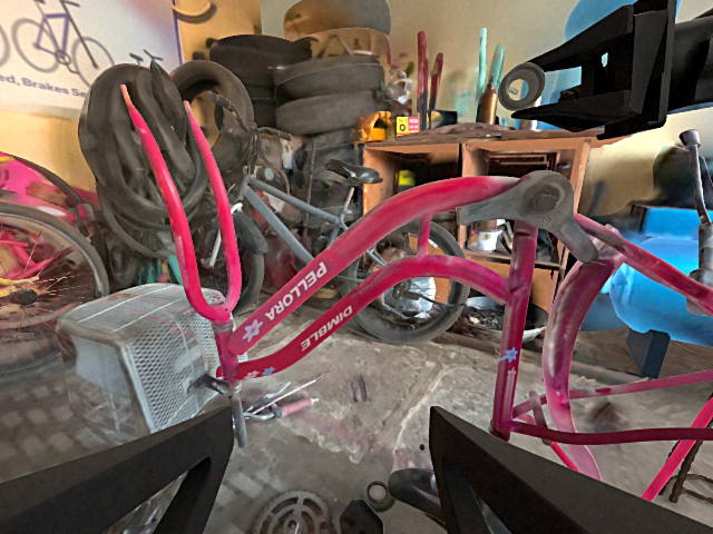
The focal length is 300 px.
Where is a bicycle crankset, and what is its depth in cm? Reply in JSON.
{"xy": [285, 526], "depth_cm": 52.3}
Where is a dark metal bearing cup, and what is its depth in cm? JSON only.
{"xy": [536, 90], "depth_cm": 26.0}
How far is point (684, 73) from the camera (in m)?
0.24
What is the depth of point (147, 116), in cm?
117.6
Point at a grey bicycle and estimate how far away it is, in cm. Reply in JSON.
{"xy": [248, 233], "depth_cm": 118.7}
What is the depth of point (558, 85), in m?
0.98
